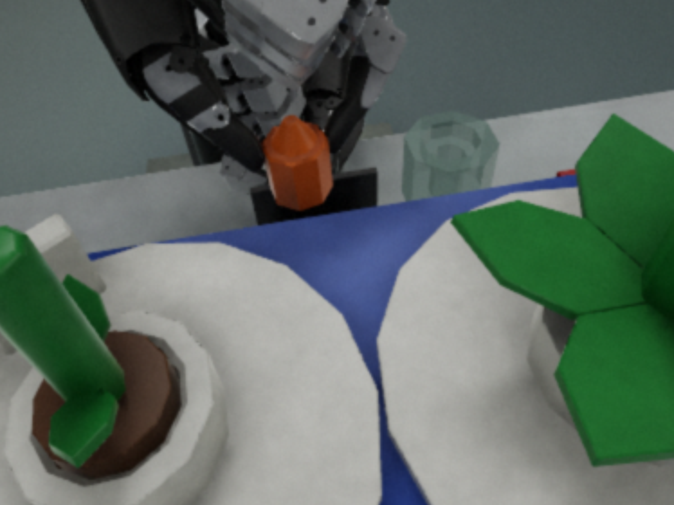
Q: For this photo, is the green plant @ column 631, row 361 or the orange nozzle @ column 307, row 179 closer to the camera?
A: green plant
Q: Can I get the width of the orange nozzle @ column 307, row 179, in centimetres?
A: 2.3
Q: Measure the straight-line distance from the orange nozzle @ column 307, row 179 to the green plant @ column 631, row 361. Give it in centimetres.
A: 13.1
